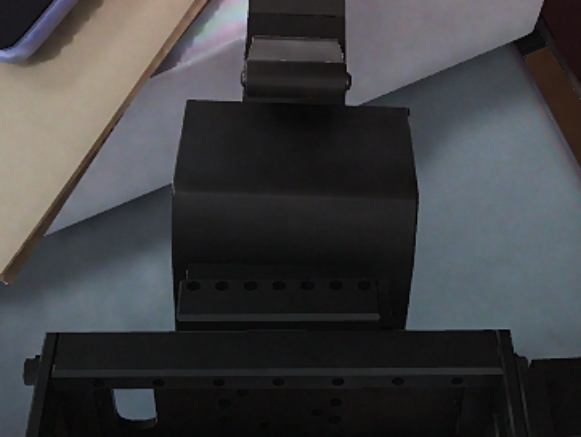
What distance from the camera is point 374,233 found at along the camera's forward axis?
25.6 cm

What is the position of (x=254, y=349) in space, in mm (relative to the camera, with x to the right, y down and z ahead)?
(-7, 27, 241)

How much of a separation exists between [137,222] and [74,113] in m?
0.147

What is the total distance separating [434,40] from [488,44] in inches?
2.04

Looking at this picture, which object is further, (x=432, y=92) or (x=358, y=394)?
(x=432, y=92)

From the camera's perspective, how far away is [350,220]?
0.255 metres

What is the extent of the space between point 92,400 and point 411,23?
0.286m

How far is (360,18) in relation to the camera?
1.519ft

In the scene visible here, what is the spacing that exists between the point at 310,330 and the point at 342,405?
0.023 metres

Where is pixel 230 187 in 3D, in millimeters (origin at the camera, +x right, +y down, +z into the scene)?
(-13, -7, 254)

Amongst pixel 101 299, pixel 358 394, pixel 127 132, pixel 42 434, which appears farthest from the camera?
pixel 101 299

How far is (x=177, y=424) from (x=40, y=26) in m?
0.201

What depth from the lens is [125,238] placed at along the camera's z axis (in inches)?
22.21

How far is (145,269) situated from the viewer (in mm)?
560

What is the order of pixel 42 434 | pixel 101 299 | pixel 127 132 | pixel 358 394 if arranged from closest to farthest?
pixel 42 434
pixel 358 394
pixel 127 132
pixel 101 299

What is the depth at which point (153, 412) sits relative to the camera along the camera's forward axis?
543mm

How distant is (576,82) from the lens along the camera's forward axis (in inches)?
22.61

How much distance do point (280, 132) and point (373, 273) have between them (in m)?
0.040

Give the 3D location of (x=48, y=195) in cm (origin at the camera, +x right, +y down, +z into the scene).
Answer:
(-8.5, -0.8, 42.1)

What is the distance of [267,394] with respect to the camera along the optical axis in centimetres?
25.6

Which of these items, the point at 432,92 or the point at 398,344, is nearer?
the point at 398,344

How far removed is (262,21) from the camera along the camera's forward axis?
32.5 centimetres
